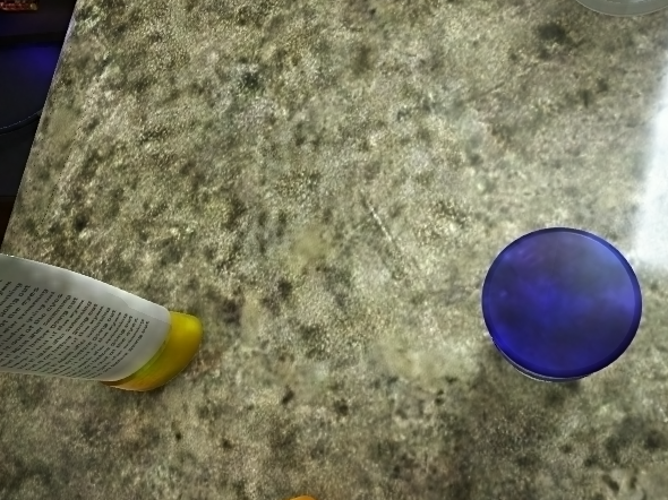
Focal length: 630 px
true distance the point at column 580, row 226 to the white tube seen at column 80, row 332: 20 centimeters
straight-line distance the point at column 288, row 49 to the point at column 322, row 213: 9 centimeters
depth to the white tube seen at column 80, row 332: 24 centimeters
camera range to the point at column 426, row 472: 26 centimeters
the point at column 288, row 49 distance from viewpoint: 32 centimeters
